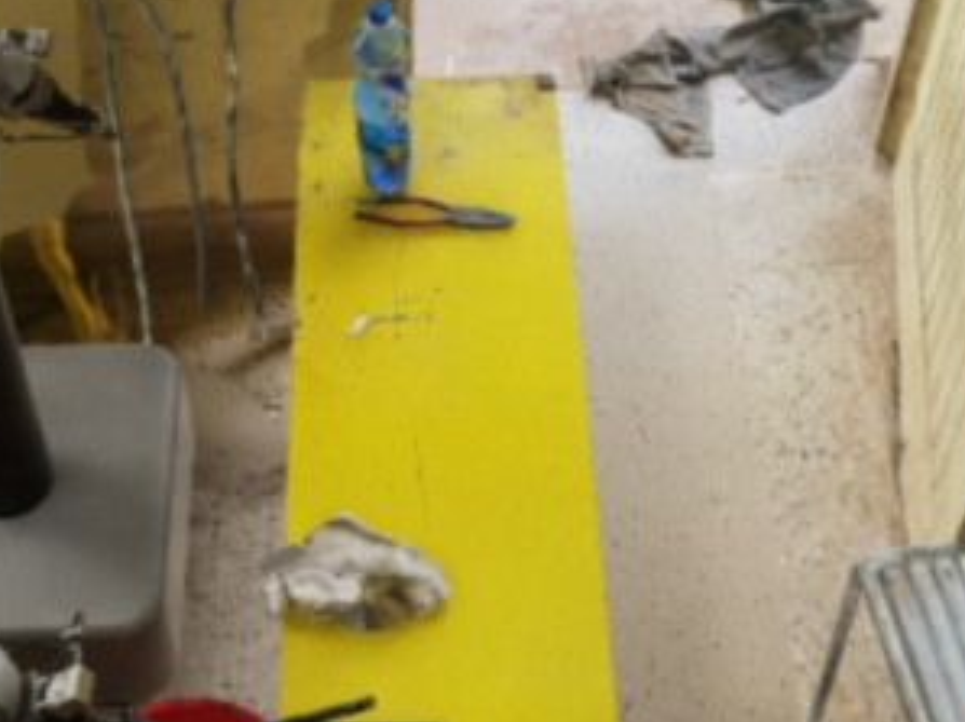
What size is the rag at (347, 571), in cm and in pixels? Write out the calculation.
Real size ≈ 20.5 cm
Opposite edges: (262, 571), (442, 571)
Apparent size = 442 - 262 = 180 px
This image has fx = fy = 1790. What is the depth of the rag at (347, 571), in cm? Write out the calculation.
Distance from the camera = focal length × real size / apparent size = 1790 × 20.5 / 180 = 203.9 cm
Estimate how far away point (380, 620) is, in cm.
199.8
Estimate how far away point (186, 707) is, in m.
2.219
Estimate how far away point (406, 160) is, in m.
2.407
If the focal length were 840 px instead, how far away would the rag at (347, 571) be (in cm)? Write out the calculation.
Distance from the camera = focal length × real size / apparent size = 840 × 20.5 / 180 = 95.7 cm
